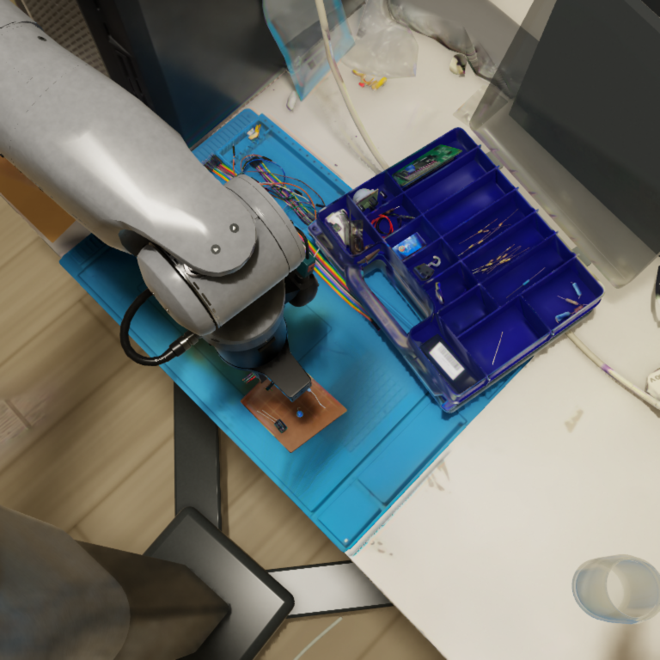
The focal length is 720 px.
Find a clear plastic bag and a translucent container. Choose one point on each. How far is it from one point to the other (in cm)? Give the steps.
Clear plastic bag: pixel (372, 44), depth ≈ 91.0 cm
Translucent container: pixel (614, 601), depth ≈ 68.9 cm
Gap across the image ≈ 65.5 cm
Depth gap = 91.0 − 68.9 = 22.1 cm
Distance = √(gap across the image² + depth gap²) = √(65.5² + 22.1²) = 69.1 cm
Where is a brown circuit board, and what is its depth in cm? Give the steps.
Position in the image: (261, 397)
Edge pixels: (268, 430), (317, 382)
Size in the image = √((317 − 268)² + (430 − 382)²) = 69 px
True size ≈ 7.2 cm
Distance = focal length × true size ÷ size in the image = 720 × 7.2 ÷ 69 = 75.1 cm
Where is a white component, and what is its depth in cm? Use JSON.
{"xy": [339, 218], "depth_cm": 77.9}
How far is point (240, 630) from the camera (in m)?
1.295
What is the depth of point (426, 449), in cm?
74.5
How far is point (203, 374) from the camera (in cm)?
77.6
